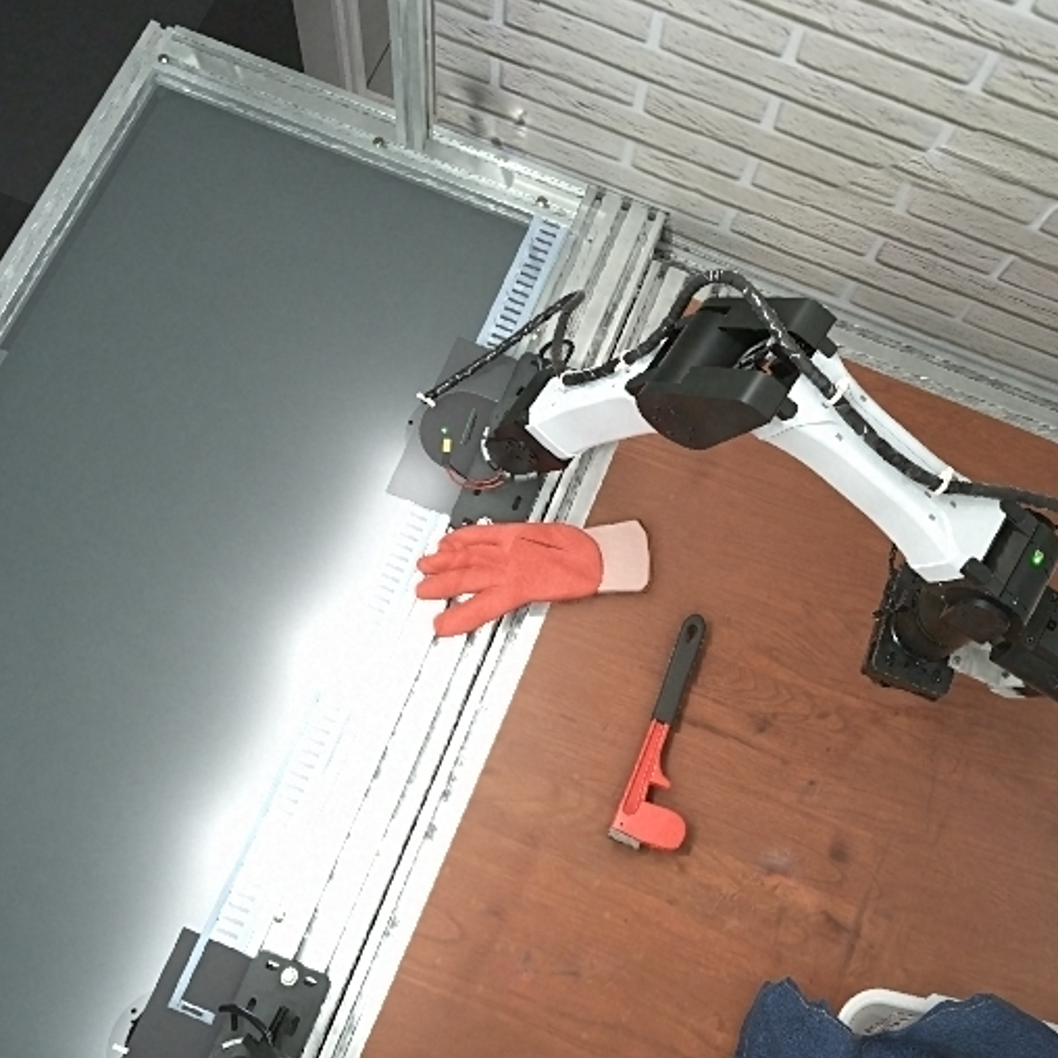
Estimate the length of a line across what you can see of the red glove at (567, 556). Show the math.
Physical size ~ 23.5 cm
Edges: (414, 592), (651, 537)
Apparent size = sqrt((651 - 414)**2 + (592 - 537)**2) = 243 px
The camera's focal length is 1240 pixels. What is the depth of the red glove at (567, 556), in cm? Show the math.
Depth = focal length * physical size / apparent size = 1240 * 23.5 / 243 = 119.9 cm
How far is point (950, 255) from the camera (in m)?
1.20
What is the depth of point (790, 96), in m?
1.09
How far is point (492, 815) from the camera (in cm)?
111.5
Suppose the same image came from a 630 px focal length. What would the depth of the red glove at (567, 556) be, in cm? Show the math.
Depth = focal length * physical size / apparent size = 630 * 23.5 / 243 = 60.9 cm
